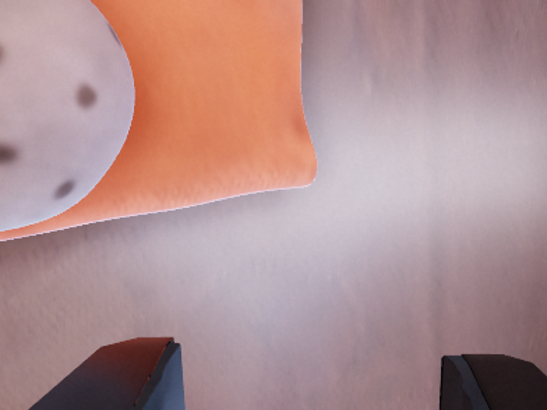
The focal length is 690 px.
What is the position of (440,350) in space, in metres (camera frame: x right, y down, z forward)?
(0.059, 0.052, 0.241)

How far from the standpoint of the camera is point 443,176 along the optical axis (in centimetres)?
21.7

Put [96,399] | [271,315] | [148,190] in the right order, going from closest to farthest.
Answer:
[96,399] → [148,190] → [271,315]

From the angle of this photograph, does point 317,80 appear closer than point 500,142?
Yes

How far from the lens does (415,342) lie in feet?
0.774

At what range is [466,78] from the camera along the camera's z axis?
0.684ft

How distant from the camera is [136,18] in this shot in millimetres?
162

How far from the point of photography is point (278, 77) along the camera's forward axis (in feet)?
0.578

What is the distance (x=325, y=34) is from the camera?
0.620ft

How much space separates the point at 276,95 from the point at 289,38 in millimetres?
15

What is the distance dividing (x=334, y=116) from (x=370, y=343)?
0.080 metres

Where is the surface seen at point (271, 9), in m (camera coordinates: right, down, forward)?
(0.000, -0.049, 0.171)

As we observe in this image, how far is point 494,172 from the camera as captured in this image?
0.734 feet

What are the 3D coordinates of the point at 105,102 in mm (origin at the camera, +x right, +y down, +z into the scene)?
(-33, -20, 139)

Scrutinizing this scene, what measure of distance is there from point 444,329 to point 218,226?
94mm

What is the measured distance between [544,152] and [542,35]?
40mm

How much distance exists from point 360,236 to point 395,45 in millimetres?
59

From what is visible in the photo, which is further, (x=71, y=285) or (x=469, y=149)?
(x=469, y=149)

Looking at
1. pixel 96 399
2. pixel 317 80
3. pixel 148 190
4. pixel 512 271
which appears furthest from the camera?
pixel 512 271

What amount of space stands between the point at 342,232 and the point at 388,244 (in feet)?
0.058

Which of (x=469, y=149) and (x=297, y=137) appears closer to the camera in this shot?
(x=297, y=137)

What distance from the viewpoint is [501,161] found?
223 mm

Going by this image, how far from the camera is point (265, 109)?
6.96 inches
